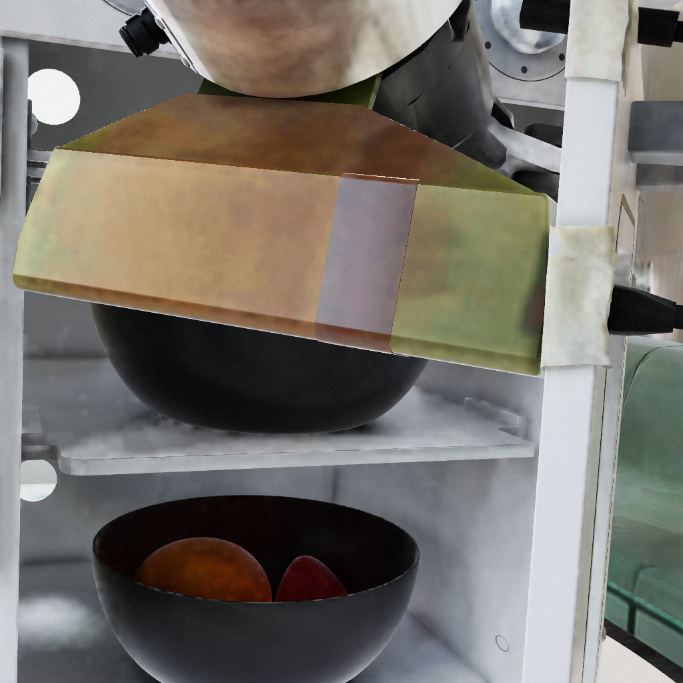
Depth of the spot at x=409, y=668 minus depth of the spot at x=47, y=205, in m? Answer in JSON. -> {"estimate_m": 0.253}
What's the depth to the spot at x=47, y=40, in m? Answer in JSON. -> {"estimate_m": 0.296}
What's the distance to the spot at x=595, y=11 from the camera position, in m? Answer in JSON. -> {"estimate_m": 0.153}
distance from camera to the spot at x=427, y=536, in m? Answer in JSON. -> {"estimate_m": 0.535}
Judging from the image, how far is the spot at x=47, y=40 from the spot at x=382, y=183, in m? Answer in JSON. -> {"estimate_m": 0.163}
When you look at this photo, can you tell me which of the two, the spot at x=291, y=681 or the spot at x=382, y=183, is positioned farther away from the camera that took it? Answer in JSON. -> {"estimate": "spot at x=291, y=681"}
